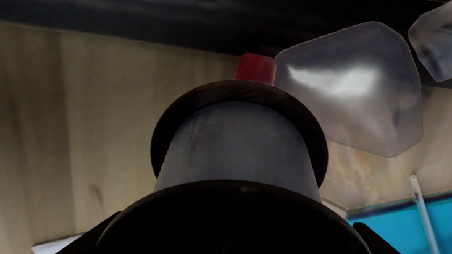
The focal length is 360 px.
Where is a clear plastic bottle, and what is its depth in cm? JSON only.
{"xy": [359, 94], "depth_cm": 16.9}
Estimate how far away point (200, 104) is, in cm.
12.6
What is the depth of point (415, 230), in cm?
25.4
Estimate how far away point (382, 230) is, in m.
0.256
